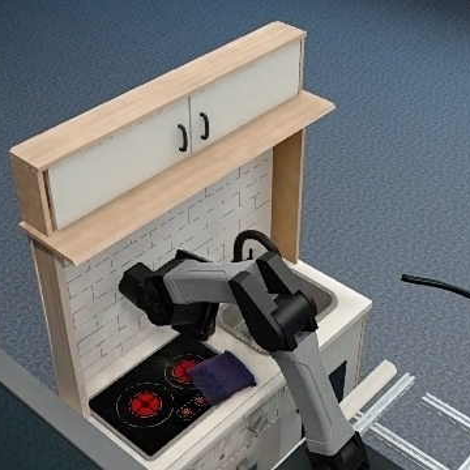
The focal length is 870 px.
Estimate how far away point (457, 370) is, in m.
2.527
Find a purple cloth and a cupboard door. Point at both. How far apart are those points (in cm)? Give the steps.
Purple cloth: pixel (209, 372), depth: about 165.6 cm
Cupboard door: pixel (216, 122), depth: about 150.7 cm
Difference in the image plane: about 45.9 cm
Depth difference = 165.6 - 150.7 = 14.9 cm
Total distance = sqrt(difference in the image plane^2 + depth difference^2) = sqrt(45.9^2 + 14.9^2) = 48.3 cm
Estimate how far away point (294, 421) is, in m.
1.804
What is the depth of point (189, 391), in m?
1.628
